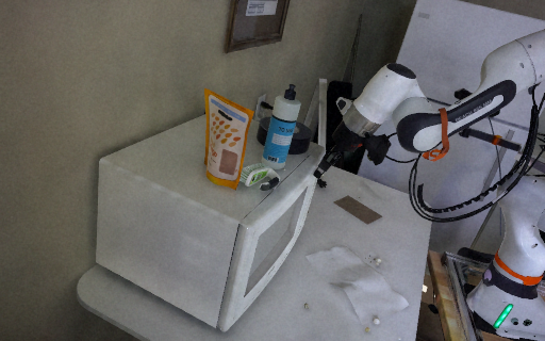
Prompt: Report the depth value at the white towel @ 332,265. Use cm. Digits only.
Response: 124.9

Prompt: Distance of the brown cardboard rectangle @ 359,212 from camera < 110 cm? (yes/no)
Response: No.

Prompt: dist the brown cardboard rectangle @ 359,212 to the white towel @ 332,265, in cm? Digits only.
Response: 37.4

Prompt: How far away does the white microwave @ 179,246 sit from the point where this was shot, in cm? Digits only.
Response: 89.6

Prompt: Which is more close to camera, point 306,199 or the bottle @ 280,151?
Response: bottle @ 280,151

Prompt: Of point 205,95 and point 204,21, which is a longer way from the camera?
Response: point 204,21

